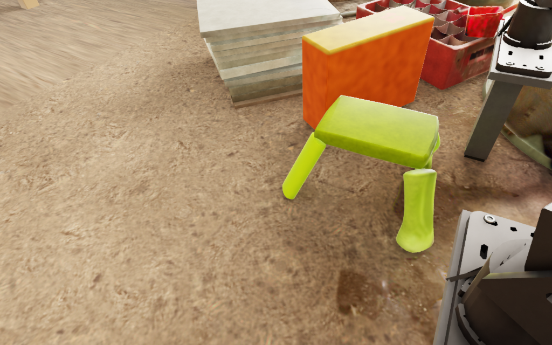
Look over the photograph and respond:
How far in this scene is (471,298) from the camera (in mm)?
232

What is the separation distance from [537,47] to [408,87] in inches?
12.08

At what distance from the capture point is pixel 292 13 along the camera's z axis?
816 mm

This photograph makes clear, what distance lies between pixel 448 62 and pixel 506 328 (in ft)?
2.558

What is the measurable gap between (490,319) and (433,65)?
80.4 cm

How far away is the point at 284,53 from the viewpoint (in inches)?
33.76

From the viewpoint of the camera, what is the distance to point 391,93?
2.611 feet

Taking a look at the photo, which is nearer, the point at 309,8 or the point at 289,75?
the point at 309,8

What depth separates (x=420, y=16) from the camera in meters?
0.721

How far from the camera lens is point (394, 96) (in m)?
0.809

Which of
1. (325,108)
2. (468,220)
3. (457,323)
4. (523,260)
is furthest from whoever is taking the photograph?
(325,108)

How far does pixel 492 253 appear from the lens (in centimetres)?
21.8

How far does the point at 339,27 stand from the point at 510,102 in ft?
1.152

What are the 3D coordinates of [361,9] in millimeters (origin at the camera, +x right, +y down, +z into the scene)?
(257, -490, 1027)

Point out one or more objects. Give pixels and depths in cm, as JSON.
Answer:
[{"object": "red cup", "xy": [484, 23], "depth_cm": 81.7}]

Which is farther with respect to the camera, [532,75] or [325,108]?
[325,108]

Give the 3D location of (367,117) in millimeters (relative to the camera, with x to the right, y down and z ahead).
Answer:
(159, -95, 591)

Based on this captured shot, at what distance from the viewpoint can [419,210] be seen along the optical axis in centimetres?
51.8
